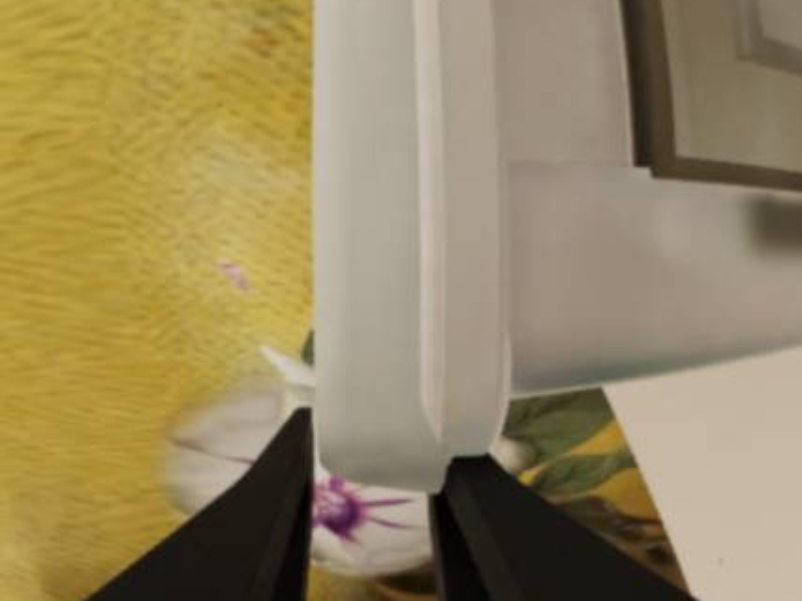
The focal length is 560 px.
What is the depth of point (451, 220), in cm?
7.9
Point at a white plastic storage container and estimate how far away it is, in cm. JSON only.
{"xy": [739, 337], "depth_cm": 8.6}
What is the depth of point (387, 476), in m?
0.089
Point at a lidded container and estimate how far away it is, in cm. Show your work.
Position in the image: (350, 243)
Edge pixels: (311, 170), (418, 162)
Size in pixels = sqrt((418 - 311)^2 + (170 - 162)^2) = 107 px
Physical size: about 1.7 cm
Distance from the camera = focal length * physical size / size in pixels = 560 * 1.7 / 107 = 8.9 cm
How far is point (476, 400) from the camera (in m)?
0.081
